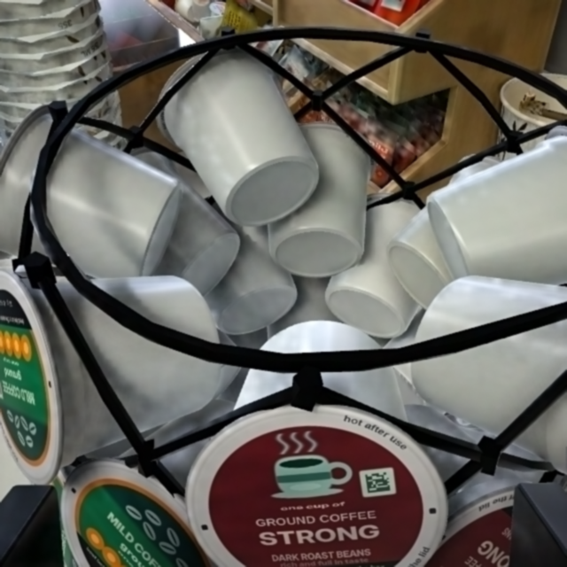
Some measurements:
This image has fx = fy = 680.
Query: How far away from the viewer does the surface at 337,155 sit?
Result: Judging by eye, the surface at 337,155 is 26.2 cm from the camera.
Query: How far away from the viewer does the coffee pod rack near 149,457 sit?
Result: Judging by eye, the coffee pod rack near 149,457 is 13.8 cm from the camera.
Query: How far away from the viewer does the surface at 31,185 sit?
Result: Judging by eye, the surface at 31,185 is 16.0 cm from the camera.
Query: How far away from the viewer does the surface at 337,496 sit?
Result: Judging by eye, the surface at 337,496 is 12.6 cm from the camera.
